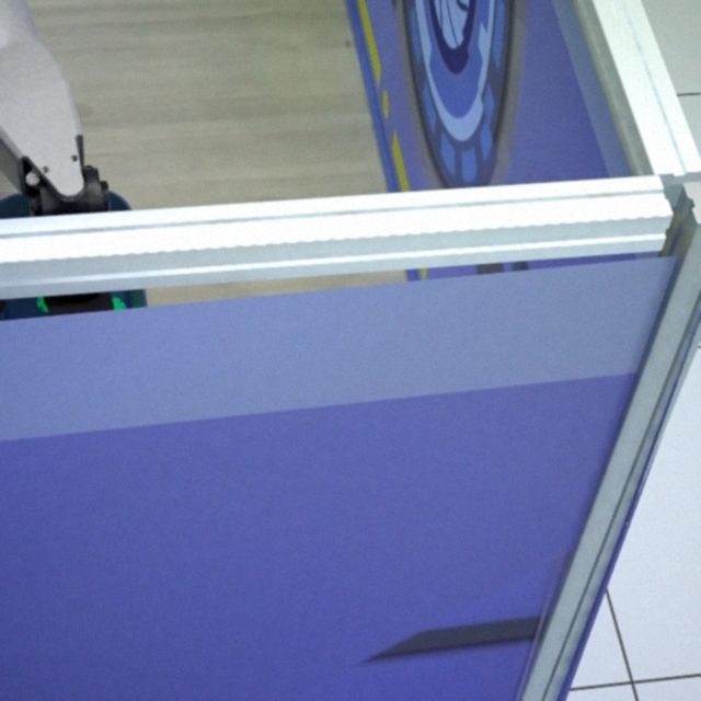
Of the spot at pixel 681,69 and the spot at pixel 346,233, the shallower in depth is the spot at pixel 346,233.
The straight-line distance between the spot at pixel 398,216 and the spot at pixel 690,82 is 2.48 m.
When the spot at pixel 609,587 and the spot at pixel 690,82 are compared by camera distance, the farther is the spot at pixel 690,82.
